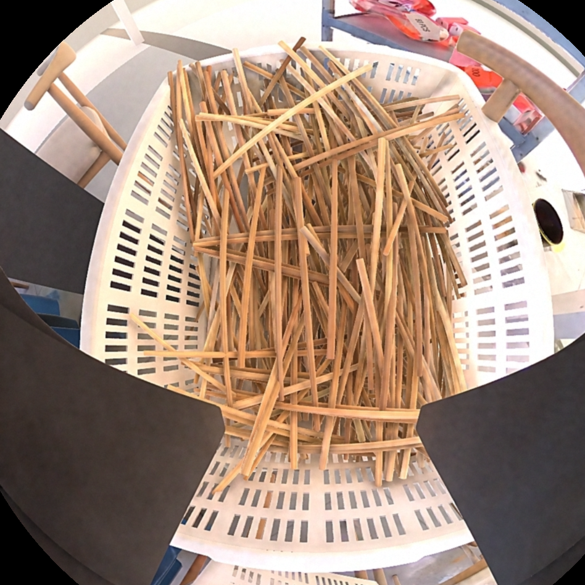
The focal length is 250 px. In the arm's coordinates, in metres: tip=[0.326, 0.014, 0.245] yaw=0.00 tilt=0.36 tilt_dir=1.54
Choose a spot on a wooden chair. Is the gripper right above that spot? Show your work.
Wooden chair: pixel (492, 105)
Spot straight below the gripper: (315, 361)
Error right in the image ≈ 0.184 m
Error up in the image ≈ 0.258 m
Image right, in the arm's axes = (cos(yaw), sin(yaw)) = (cos(0.00), sin(0.00)) = (1.000, 0.000)
Image up, in the arm's axes = (-sin(yaw), cos(yaw)) = (0.000, 1.000)
Move = error right × image right + error up × image up = 0.184 × (1.000, 0.000) + 0.258 × (0.000, 1.000) = (0.184, 0.258) m
Goal = tip + move = (0.326, 0.014) + (0.184, 0.258) = (0.510, 0.272) m
Distance to move = √(0.184² + 0.258²) = 0.317 m
Lined up (within 0.02 m)? 0.317 ≥ 0.02, so no
